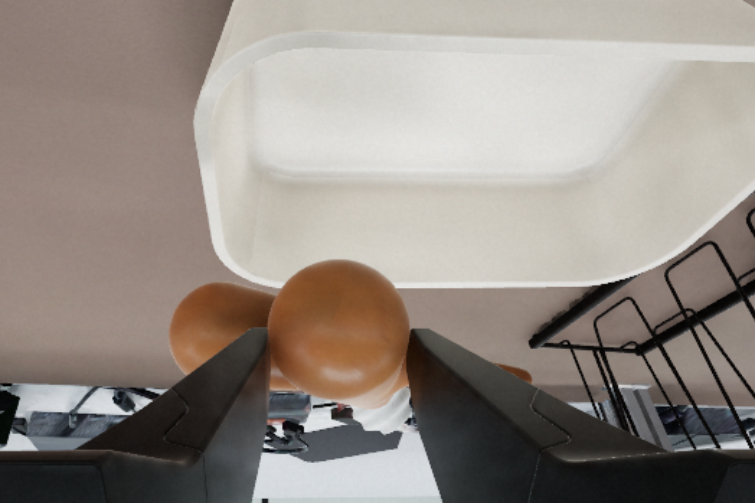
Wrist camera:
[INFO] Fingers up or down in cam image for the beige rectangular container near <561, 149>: Up.
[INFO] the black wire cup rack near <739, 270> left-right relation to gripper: Right.
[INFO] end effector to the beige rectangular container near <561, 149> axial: 14.6 centimeters.
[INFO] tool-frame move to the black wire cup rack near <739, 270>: 34.5 centimeters right, 8.7 centimeters down and 27.3 centimeters forward.
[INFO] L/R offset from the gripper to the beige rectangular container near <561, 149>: 11.7 centimeters right.
